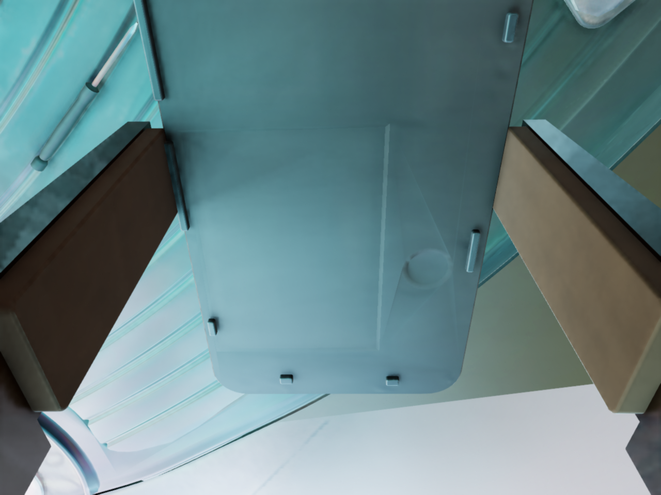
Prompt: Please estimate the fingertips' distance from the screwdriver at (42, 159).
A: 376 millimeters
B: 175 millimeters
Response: B

